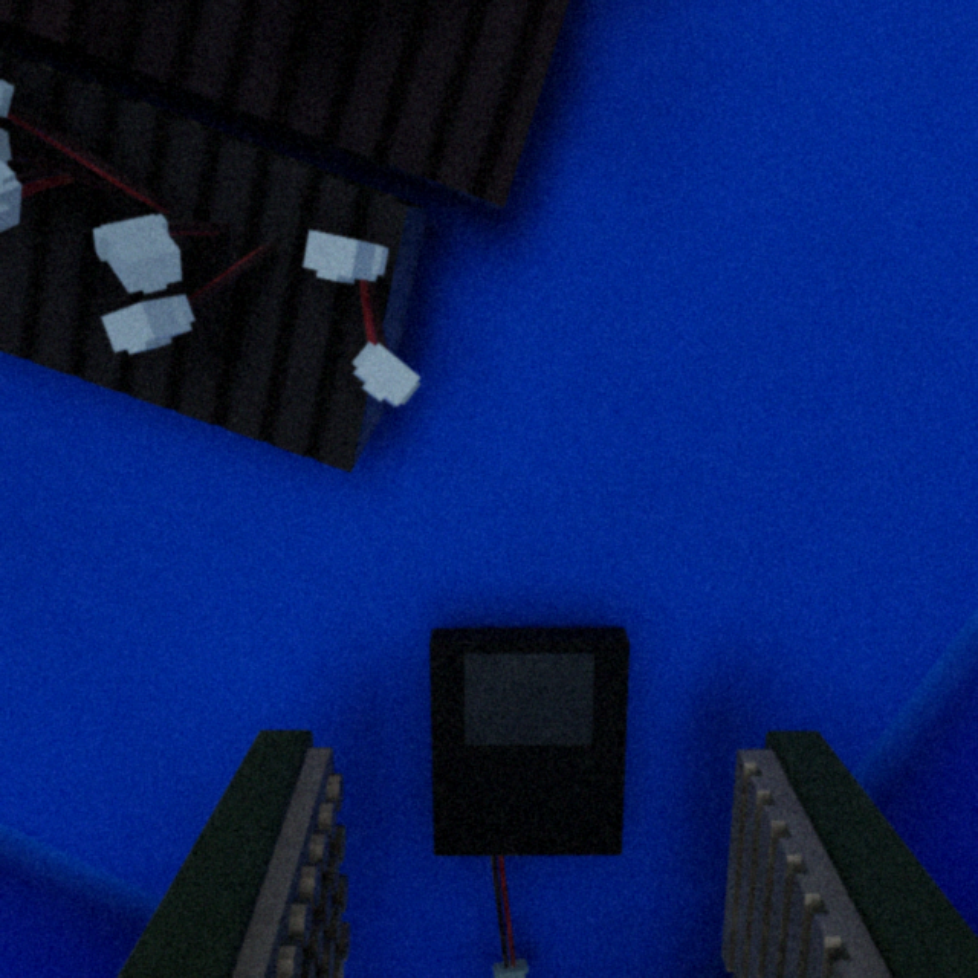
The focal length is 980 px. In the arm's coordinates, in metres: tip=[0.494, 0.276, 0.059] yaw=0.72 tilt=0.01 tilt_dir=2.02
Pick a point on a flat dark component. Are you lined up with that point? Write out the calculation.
Flat dark component: pixel (514, 702)
Going straight down, the gripper lands at: (524, 682)
Gap right in the picture: about -0.002 m
Gap up in the picture: about -0.002 m
Picture right, in the arm's axes = (cos(yaw), sin(yaw)) = (cos(0.72), sin(0.72)) = (0.752, 0.659)
Picture up, in the arm's axes = (-sin(yaw), cos(yaw)) = (-0.659, 0.752)
Move = gap right * picture right + gap up * picture up = -0.002 * (0.752, 0.659) + (-0.002) * (-0.659, 0.752) = (0.000, -0.003) m
Target = tip + move = (0.494, 0.276) + (0.000, -0.003) = (0.494, 0.273) m
Length of the move = sqrt(0.000^2 + (-0.003)^2) = 0.003 m
Lined up (within 0.02 m)? 0.003 < 0.02, so yes
